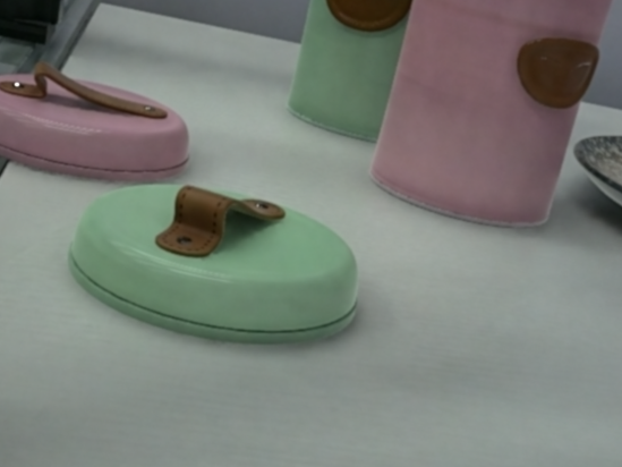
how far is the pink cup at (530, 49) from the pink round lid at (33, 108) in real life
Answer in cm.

24.6

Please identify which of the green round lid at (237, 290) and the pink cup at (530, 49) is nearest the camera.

green round lid

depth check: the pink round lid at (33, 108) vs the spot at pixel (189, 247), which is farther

pink round lid at (33, 108)

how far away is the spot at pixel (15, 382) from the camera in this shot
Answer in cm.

30.8

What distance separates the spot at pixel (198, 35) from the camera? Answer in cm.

94.4

